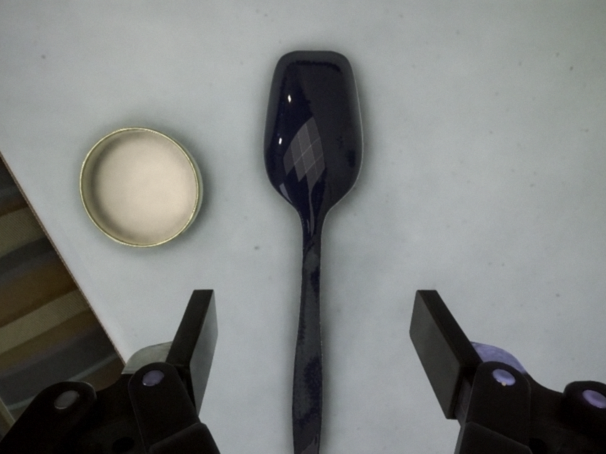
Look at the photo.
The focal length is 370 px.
[request] How far off is the dark spatula located at (305, 172) from whoever took this picture?
[reply] 18.4 cm
[request] What's the depth of the jar lid located at (126, 174) in this frame?
[reply] 20.4 cm
[request] Distance of the spot at (11, 77) from the lens?
[reply] 19.6 cm
[request] camera to the spot at (483, 77) distance pls
[reply] 20.6 cm
[request] How far do you reckon the spot at (168, 82) is from the spot at (482, 49)?
[reply] 17.2 cm
